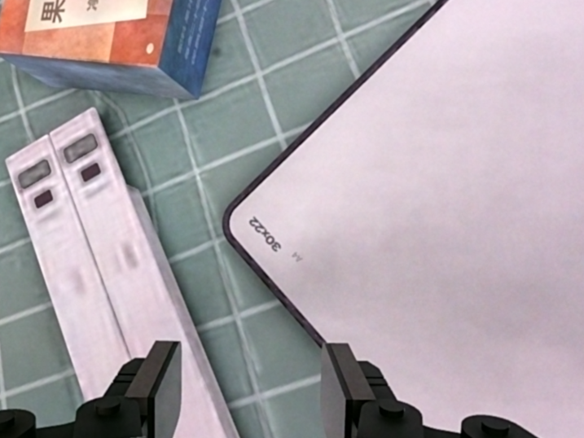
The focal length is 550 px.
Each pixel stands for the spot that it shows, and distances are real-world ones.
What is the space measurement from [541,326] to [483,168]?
0.232 ft

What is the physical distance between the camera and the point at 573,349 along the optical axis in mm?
229

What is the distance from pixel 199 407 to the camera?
0.248 meters

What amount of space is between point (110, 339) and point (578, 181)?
0.224 meters

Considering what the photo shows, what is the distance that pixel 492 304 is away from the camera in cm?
23.8

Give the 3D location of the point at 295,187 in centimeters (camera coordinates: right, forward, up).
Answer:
(0.1, 26.5, 1.5)

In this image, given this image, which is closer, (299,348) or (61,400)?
(299,348)

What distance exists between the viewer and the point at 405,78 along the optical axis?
0.856 ft

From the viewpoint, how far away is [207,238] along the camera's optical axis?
0.278 m

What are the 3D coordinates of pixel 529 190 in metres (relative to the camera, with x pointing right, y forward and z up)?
(0.103, 0.241, 0.012)

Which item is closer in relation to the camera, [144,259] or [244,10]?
[144,259]

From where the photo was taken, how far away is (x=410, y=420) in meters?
0.109

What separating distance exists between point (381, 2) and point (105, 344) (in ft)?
0.718

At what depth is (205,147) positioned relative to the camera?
28.6 cm

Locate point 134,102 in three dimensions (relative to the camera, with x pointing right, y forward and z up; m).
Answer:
(-0.088, 0.300, 0.065)

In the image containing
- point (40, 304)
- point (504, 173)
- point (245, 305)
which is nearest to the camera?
point (504, 173)

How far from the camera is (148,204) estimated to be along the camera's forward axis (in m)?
0.288

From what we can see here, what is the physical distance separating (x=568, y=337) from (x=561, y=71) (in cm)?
11.5

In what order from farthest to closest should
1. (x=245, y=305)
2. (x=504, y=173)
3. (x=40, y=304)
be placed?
(x=40, y=304) > (x=245, y=305) > (x=504, y=173)

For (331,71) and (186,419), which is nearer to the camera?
(186,419)

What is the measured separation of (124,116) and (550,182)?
0.217 m

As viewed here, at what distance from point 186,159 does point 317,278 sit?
0.095 meters

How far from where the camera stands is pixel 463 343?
0.781 feet
